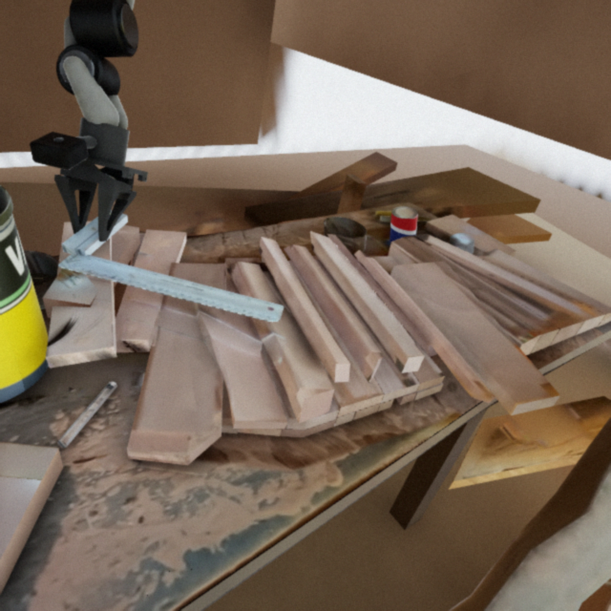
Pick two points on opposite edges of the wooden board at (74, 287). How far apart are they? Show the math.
True size ≈ 6.1 cm
Edges: (44, 296), (92, 283)
Apparent size = sqrt((92 - 44)^2 + (296 - 283)^2) = 50 px
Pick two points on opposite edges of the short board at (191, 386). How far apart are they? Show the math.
True size ≈ 9.4 cm
Edges: (144, 375), (222, 394)
Apparent size = sqrt((222 - 144)^2 + (394 - 375)^2) = 80 px
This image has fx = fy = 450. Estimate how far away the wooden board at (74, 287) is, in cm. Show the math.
Distance = focal length * true size / apparent size = 450 * 6.1 / 50 = 54.9 cm
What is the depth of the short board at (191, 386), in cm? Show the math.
Distance = focal length * true size / apparent size = 450 * 9.4 / 80 = 52.9 cm
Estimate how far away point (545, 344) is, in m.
0.777
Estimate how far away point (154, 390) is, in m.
0.509
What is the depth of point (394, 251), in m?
0.912
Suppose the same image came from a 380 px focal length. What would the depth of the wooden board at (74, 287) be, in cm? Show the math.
Distance = focal length * true size / apparent size = 380 * 6.1 / 50 = 46.4 cm
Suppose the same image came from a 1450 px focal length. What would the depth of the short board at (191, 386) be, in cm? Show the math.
Distance = focal length * true size / apparent size = 1450 * 9.4 / 80 = 170.4 cm
